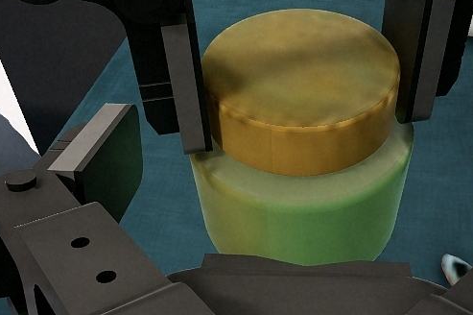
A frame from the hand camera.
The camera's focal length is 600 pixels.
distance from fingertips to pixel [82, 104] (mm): 230
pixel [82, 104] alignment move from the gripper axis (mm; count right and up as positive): [-133, -65]
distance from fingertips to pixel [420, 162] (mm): 167
